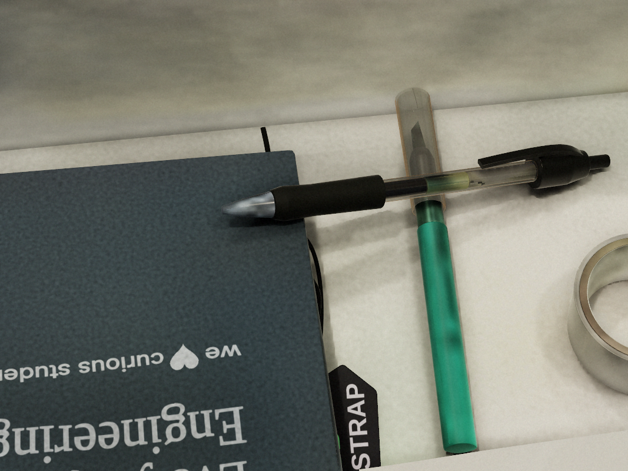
### How far away from the viewer does the black gel pen at x=364, y=196 sit?
0.427 m

### Any idea how far the black gel pen at x=364, y=196 is from the tape roll at x=614, y=260?
0.084 m

### I'd like the distance from the camera to the spot at pixel x=52, y=436.
0.382 m

### Estimate the camera's range to the green stick at x=448, y=341.
0.419 m

### Which sits closer to the camera, the spot at pixel x=102, y=444 or the spot at pixel x=540, y=256, in this frame?
the spot at pixel x=102, y=444

### Does the tape roll at x=614, y=260 sit beyond the 0.2 m mark from the camera? Answer yes or no.
yes

